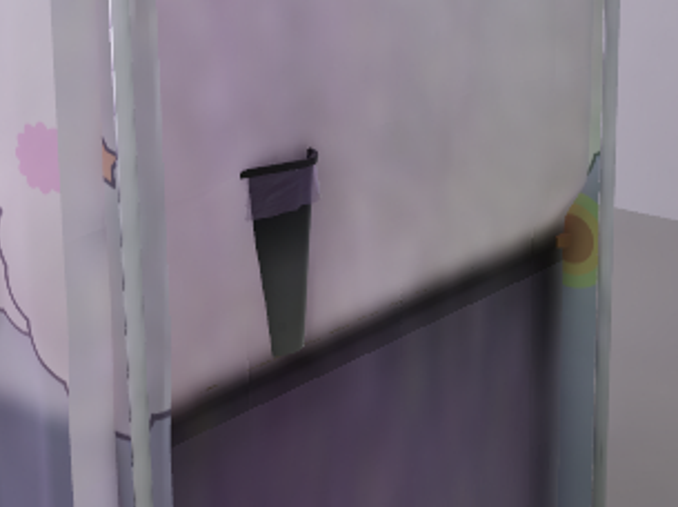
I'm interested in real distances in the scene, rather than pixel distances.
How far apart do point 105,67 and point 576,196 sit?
111.6 centimetres

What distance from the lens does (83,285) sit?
2666 millimetres

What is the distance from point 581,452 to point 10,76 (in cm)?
135.9

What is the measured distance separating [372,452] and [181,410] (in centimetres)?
45.5

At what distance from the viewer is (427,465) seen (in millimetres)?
3353

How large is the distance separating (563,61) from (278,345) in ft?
2.292

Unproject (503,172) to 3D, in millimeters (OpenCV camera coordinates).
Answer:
(255, -126, 3330)

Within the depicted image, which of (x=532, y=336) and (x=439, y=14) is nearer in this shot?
(x=439, y=14)

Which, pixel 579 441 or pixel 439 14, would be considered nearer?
pixel 439 14

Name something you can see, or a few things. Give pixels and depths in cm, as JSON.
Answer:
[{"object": "dark grey trash bin", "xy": [290, 279], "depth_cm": 296.9}, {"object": "purple bin liner", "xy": [276, 192], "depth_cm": 291.1}]

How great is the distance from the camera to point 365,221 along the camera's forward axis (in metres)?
3.102

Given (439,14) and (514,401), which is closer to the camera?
(439,14)

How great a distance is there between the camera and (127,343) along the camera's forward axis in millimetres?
2642

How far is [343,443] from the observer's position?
316.6 cm

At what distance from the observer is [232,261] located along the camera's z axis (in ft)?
9.495

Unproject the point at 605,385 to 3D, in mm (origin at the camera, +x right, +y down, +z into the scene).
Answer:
(444, 220, 3580)

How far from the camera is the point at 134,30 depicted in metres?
2.550

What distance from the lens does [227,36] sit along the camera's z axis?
9.122 feet
